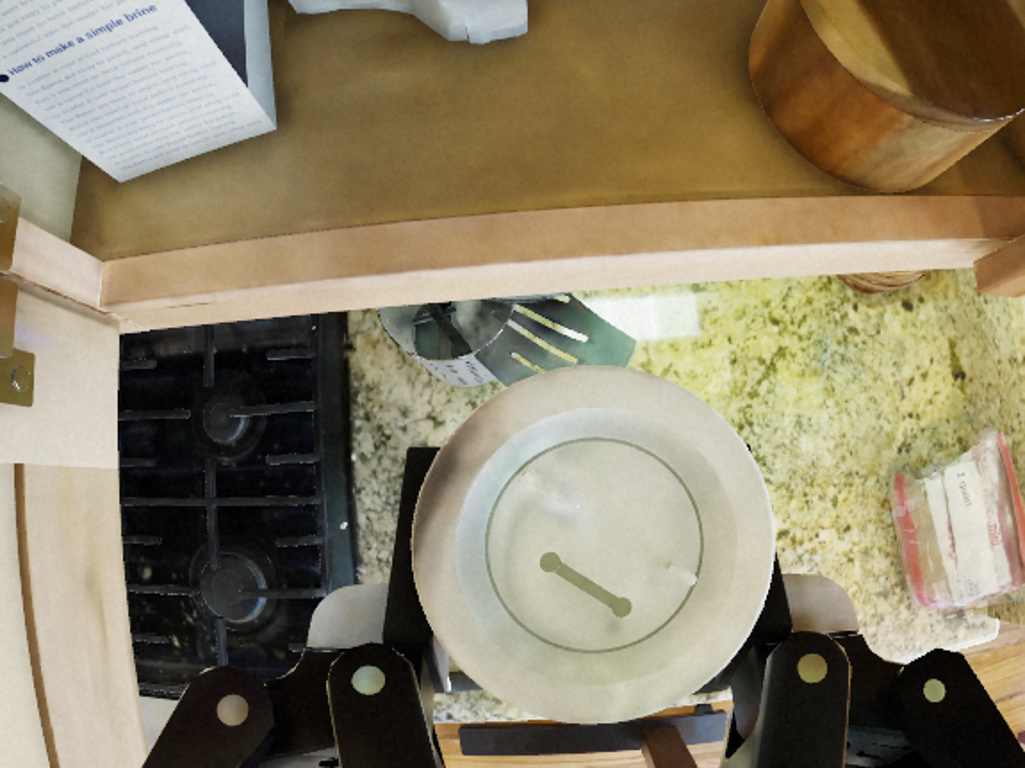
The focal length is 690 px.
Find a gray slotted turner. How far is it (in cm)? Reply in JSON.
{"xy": [619, 353], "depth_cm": 52.1}
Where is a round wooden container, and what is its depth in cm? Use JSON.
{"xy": [851, 34], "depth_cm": 17.3}
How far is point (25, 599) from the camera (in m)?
0.164
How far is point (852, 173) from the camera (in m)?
0.224
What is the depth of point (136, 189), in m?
0.237
